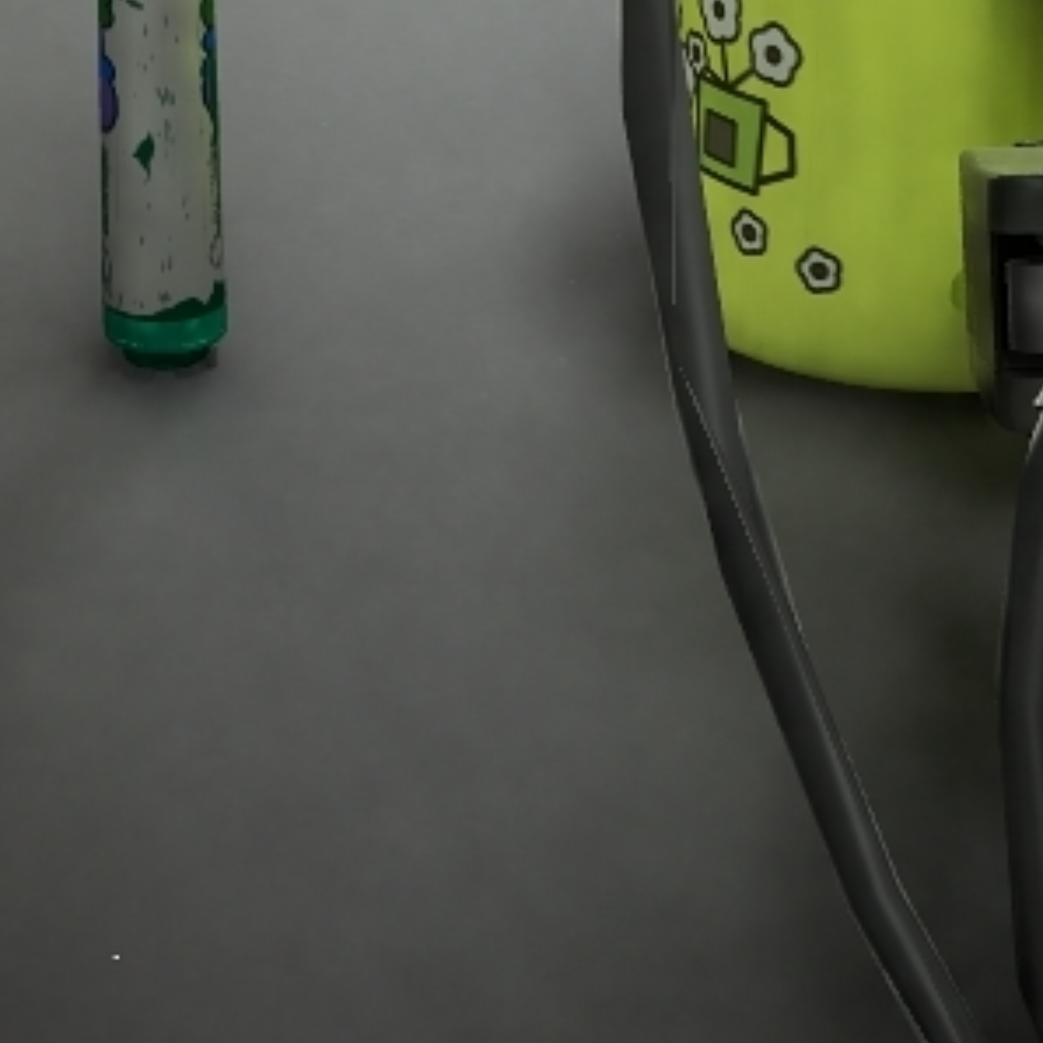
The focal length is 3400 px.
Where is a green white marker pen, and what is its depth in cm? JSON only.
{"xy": [148, 43], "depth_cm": 51.3}
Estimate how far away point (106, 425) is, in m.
0.522
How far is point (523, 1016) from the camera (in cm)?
38.2
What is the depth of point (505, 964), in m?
0.392
